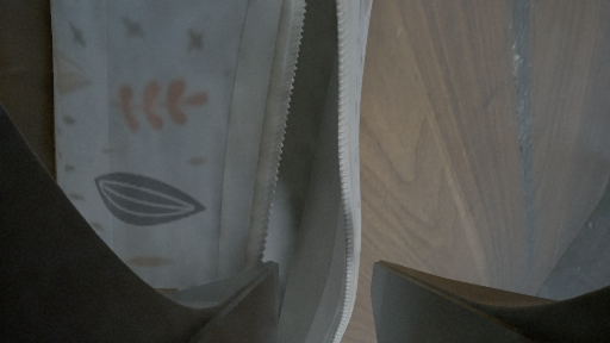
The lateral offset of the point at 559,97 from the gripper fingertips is one hundred ninety-five millimetres to the right.
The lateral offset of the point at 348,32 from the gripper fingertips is four millimetres to the right.
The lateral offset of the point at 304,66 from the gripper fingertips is six millimetres to the left.
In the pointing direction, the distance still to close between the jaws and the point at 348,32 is sixteen millimetres.
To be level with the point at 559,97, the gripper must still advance two hundred fifty-four millimetres.
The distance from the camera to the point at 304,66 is one hundred forty-seven millimetres.
